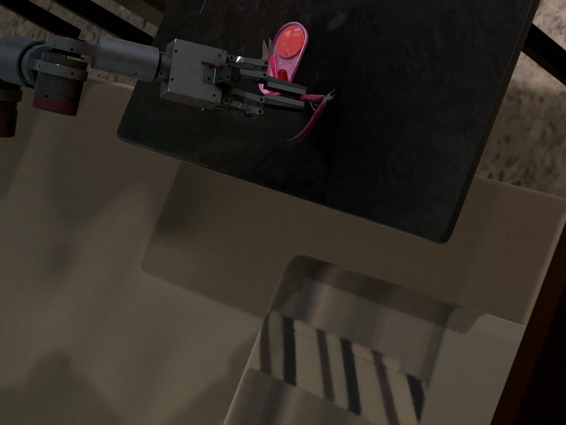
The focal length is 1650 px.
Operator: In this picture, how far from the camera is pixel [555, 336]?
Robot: 2.13 m
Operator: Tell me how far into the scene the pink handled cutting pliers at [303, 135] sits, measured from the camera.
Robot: 2.43 m
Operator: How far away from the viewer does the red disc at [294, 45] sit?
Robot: 2.59 m
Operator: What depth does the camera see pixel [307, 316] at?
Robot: 2.59 m
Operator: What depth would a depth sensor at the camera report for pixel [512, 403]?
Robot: 2.12 m
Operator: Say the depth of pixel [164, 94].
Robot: 2.38 m
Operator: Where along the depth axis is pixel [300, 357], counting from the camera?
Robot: 2.58 m
